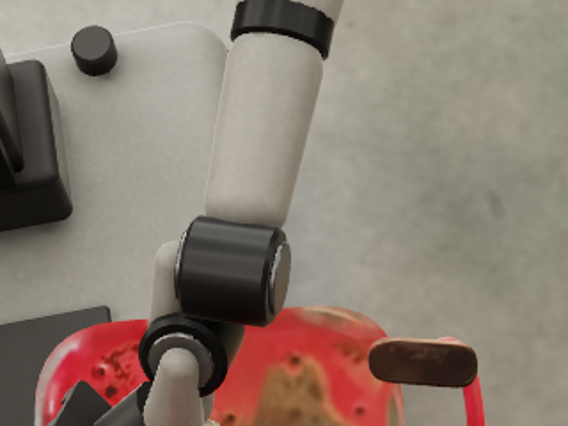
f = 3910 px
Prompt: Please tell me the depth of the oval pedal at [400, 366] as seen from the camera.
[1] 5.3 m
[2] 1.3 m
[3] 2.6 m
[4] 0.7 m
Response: [3] 2.6 m

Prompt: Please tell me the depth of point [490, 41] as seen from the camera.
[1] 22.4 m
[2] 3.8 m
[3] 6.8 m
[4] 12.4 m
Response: [2] 3.8 m

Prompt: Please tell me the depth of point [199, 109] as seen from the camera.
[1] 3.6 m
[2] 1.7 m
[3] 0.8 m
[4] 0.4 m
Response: [1] 3.6 m

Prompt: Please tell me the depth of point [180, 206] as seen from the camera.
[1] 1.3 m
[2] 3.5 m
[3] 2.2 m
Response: [2] 3.5 m

